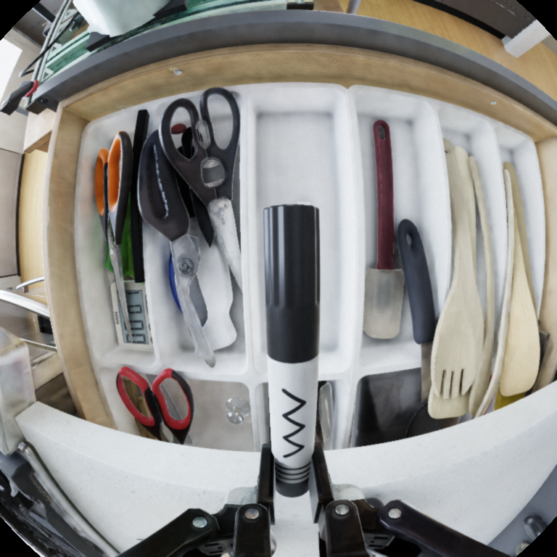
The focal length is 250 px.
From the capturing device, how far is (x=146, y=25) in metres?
0.199

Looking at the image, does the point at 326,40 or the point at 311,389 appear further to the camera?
the point at 326,40

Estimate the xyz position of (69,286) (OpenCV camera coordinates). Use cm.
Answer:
(-22.0, 0.9, 20.1)

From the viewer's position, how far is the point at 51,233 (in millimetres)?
172

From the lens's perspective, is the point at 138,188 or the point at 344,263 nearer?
the point at 138,188

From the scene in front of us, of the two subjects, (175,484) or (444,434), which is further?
(444,434)

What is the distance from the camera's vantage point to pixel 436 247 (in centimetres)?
21.7

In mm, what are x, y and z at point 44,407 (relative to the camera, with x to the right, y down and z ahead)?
(-237, 130, 152)

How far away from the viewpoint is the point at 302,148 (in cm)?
23.3

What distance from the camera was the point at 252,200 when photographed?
8.71 inches

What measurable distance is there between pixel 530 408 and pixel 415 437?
5.21 inches

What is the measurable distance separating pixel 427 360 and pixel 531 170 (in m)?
0.297

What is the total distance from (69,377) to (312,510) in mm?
261

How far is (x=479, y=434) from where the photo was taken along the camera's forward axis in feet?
0.420

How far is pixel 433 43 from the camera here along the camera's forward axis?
117 millimetres

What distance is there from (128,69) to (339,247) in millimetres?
276

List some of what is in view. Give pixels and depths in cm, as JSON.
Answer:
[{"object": "wooden turner", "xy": [528, 362], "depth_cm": 18.1}, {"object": "black-and-white marker", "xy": [295, 422], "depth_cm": 8.6}, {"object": "dark red handled spatula", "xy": [378, 312], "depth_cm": 24.4}, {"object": "wooden fork", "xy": [466, 349], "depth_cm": 19.9}, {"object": "black handled scissors", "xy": [164, 197], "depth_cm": 19.2}, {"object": "dark handled turner", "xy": [415, 273], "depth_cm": 21.4}]

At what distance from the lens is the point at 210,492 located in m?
0.114
